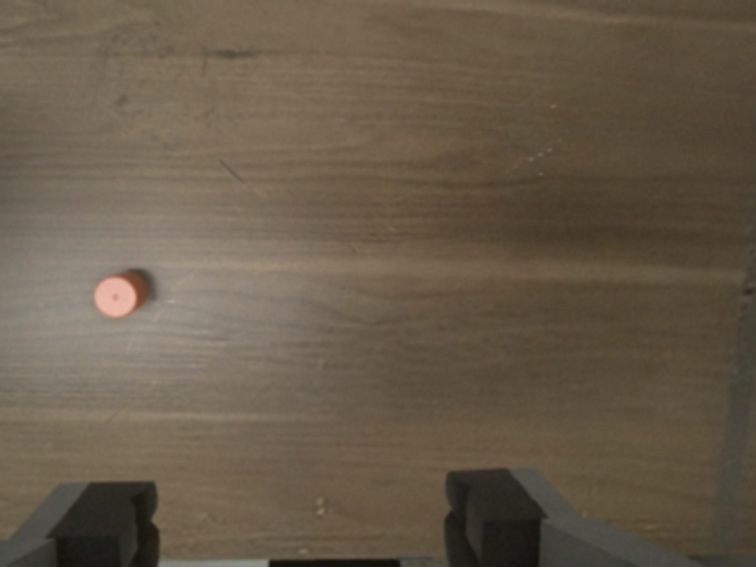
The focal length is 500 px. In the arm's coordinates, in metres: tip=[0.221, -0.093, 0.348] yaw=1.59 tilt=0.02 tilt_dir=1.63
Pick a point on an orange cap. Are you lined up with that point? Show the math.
Orange cap: at (134, 293)
Spot straight below the gripper: (293, 293)
Error right in the picture ≈ -0.099 m
Error up in the picture ≈ 0.004 m
Picture right, in the arm's axes = (cos(yaw), sin(yaw)) = (cos(1.59), sin(1.59)) = (-0.019, 1.000)
Picture up, in the arm's axes = (-sin(yaw), cos(yaw)) = (-1.000, -0.019)
Move = error right × picture right + error up × picture up = -0.099 × (-0.019, 1.000) + 0.004 × (-1.000, -0.019) = (-0.002, -0.099) m
New position = tip + move = (0.221, -0.093) + (-0.002, -0.099) = (0.219, -0.192) m
Length of the move = √((-0.002)² + (-0.099)²) = 0.099 m
Lined up (within 0.02 m)? 0.099 ≥ 0.02, so no
